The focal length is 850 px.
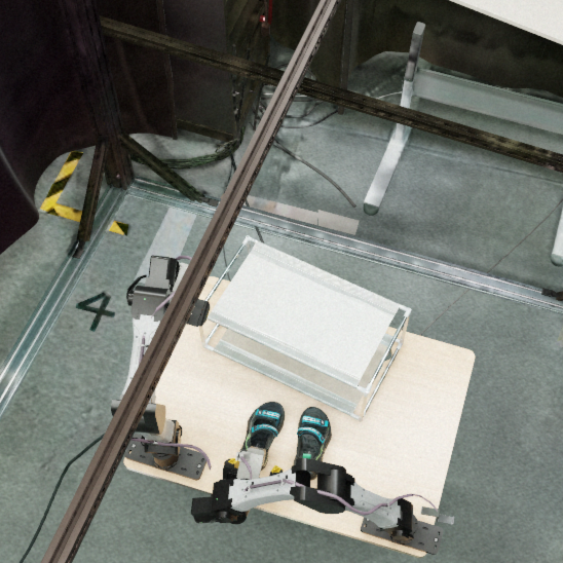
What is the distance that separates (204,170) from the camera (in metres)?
3.467

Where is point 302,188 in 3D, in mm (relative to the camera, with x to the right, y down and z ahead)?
(89, -368, 3426)

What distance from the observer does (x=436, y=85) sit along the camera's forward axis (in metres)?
3.312

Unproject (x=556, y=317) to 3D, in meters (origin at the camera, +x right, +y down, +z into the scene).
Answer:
(1.036, 0.137, 3.125)

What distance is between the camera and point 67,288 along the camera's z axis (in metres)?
3.153

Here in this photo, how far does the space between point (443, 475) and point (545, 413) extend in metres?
0.925

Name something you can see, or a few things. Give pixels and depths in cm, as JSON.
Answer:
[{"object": "black sandal", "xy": [315, 442], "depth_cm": 218.2}]

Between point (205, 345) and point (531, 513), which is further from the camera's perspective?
point (531, 513)

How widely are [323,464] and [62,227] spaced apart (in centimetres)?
185.8

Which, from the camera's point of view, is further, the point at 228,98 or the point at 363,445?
the point at 228,98

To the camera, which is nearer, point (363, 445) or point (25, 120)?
point (363, 445)

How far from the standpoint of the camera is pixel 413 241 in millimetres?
3298

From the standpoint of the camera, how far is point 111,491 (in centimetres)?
278.2

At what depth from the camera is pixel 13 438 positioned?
113.28 inches

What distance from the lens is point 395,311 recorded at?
219.3 cm

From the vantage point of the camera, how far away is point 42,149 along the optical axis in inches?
133.26

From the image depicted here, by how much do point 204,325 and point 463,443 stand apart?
3.458 feet

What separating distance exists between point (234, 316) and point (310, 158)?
1462 mm
